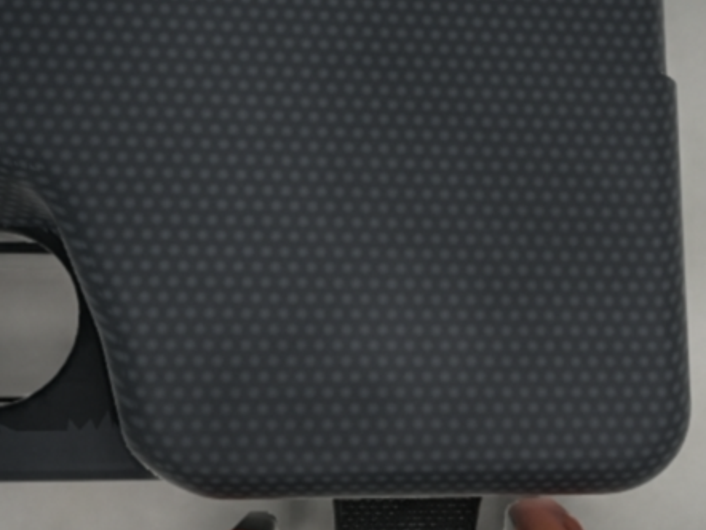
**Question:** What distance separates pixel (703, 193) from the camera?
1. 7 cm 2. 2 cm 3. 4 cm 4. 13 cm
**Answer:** 4

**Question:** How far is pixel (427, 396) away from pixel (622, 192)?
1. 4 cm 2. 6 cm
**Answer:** 1

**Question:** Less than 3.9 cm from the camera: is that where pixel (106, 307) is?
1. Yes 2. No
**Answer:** 2

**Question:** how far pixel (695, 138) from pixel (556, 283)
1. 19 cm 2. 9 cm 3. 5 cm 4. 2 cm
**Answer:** 2

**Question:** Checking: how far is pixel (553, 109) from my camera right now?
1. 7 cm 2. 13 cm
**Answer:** 1

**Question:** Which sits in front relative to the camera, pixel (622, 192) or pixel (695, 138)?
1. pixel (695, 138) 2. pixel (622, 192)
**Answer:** 2

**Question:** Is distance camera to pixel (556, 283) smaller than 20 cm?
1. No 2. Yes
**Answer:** 2

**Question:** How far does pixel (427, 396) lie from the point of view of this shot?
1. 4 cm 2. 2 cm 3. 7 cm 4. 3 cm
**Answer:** 3

